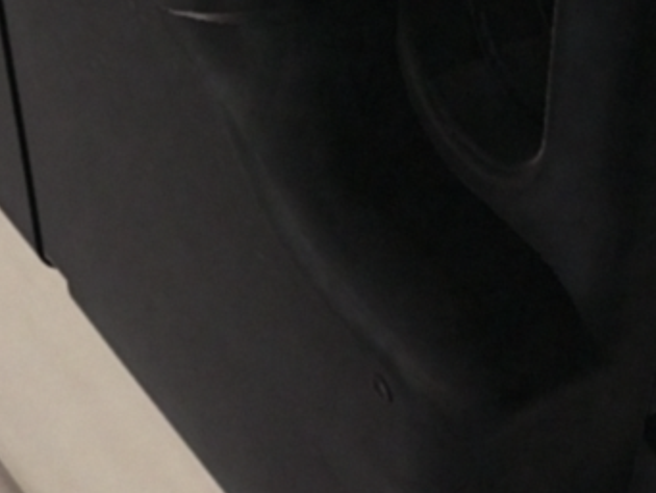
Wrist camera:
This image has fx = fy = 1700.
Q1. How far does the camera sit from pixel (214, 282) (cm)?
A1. 22.7 cm

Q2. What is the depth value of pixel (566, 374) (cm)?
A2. 18.8 cm

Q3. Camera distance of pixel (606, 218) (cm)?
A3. 17.5 cm

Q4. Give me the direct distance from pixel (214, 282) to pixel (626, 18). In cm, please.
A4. 8.6 cm

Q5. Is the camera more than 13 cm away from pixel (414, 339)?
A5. yes

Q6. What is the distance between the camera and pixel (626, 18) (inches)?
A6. 6.2 in

